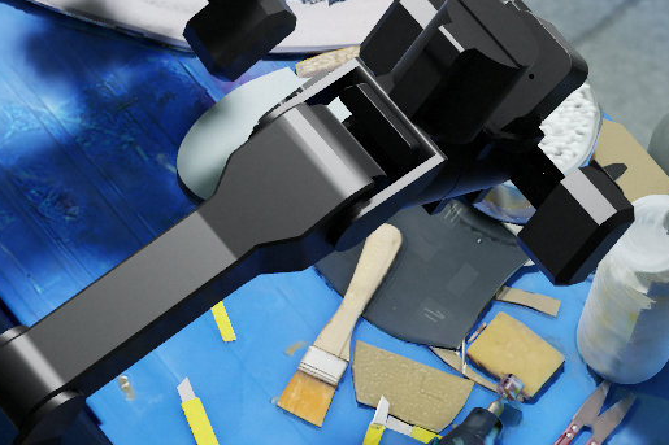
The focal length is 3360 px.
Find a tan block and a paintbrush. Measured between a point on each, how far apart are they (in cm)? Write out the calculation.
Tan block: at (531, 360), depth ≈ 218.8 cm
Paintbrush: at (308, 405), depth ≈ 216.8 cm
Difference across the image ≈ 14.8 cm
Depth difference = 218.8 − 216.8 = 2.0 cm
Straight-line distance = √(difference across the image² + depth difference²) = √(14.8² + 2.0²) = 14.9 cm
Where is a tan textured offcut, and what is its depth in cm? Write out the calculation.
Location: (413, 392)
Opposite edges: (350, 370), (461, 410)
Span in the image = √((461 − 350)² + (410 − 370)²) = 118 px
Physical span ≈ 7.6 cm
Distance = focal length × physical span ÷ span in the image = 3360 × 7.6 ÷ 118 = 216.4 cm
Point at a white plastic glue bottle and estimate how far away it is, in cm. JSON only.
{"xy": [643, 344], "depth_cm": 213.5}
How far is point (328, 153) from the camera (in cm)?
173.6
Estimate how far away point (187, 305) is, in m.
1.718
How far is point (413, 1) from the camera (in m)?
1.903
